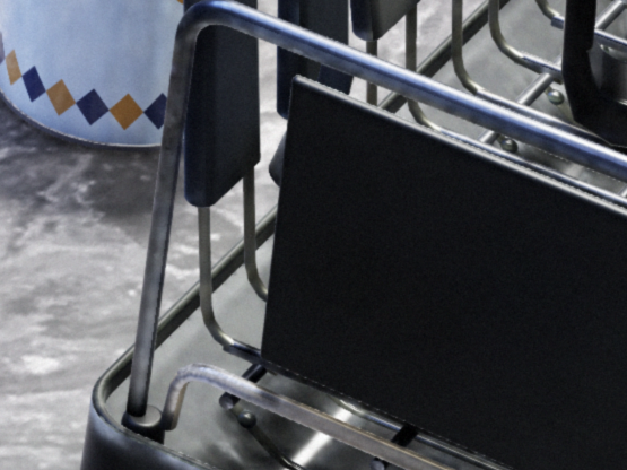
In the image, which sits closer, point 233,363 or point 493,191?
point 493,191

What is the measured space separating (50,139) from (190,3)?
228 mm

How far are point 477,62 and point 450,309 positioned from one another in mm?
236

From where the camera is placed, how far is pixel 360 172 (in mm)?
958

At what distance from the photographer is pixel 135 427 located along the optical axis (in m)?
1.029

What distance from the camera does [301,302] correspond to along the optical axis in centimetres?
98.6

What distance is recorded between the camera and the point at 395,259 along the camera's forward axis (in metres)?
0.966

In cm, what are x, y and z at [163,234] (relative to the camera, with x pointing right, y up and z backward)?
(-3.5, 0.0, -100.0)

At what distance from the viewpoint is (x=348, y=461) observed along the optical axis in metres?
1.075

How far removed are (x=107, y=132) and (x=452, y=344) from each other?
0.251 metres

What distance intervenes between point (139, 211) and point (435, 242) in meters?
0.235

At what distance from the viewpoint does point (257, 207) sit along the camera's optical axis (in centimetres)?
118.7

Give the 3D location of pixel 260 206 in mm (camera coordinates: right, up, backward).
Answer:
(-15, 8, -1188)

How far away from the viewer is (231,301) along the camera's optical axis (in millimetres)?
1088

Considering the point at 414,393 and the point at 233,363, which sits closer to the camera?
the point at 414,393

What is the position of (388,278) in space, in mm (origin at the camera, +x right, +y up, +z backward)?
(17, -10, -970)

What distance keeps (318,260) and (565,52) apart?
0.468 ft

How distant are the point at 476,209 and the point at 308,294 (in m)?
0.056

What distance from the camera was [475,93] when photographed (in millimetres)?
1129

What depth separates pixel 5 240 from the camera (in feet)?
3.814
